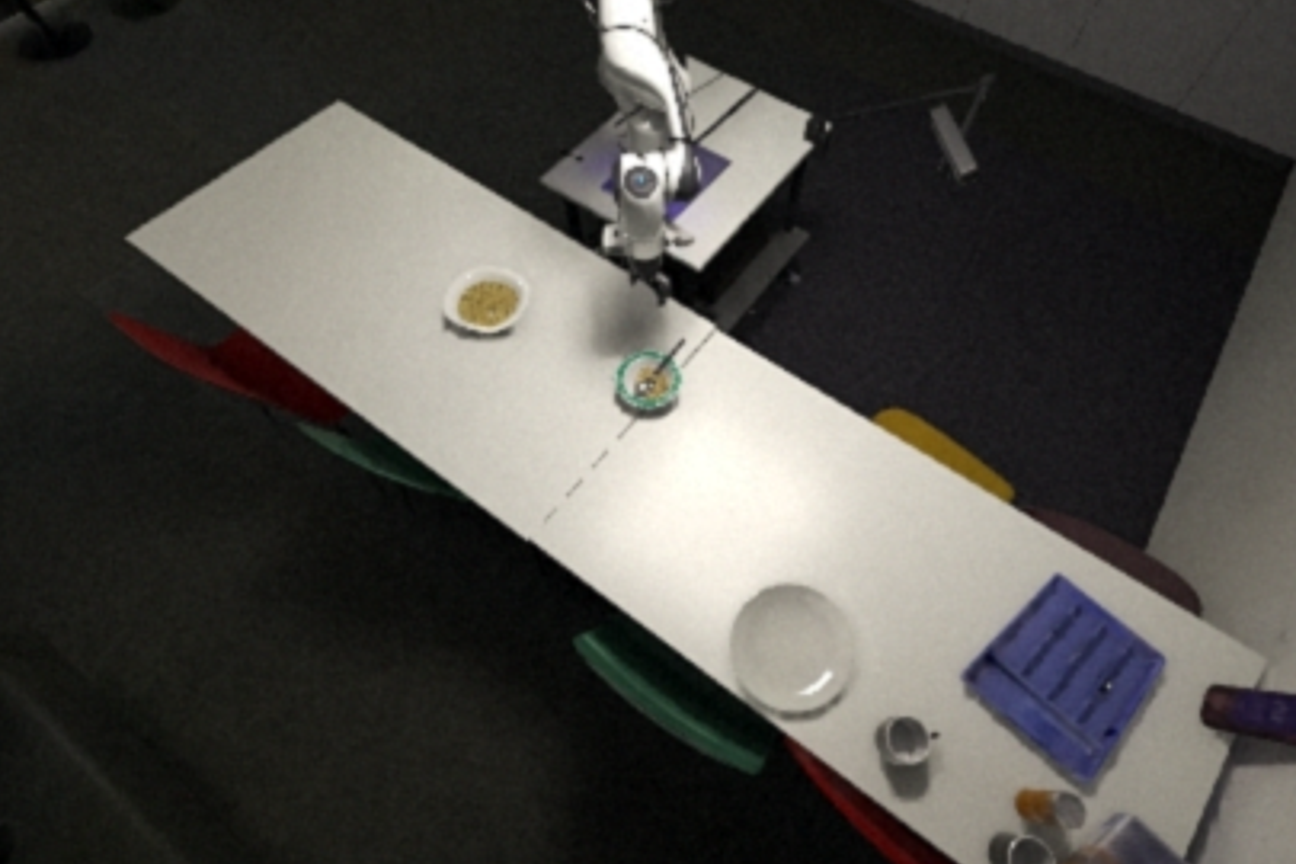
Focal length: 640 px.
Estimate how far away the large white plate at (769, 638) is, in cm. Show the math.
Physical size ≈ 26.0 cm
Edges: (745, 603), (836, 693)
Size in the image = √((836 − 745)² + (693 − 603)²) = 128 px
Depth = focal length × physical size ÷ size in the image = 640 × 26.0 ÷ 128 = 130.0 cm
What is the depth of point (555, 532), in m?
1.47
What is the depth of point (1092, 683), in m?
1.37
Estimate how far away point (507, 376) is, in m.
1.65
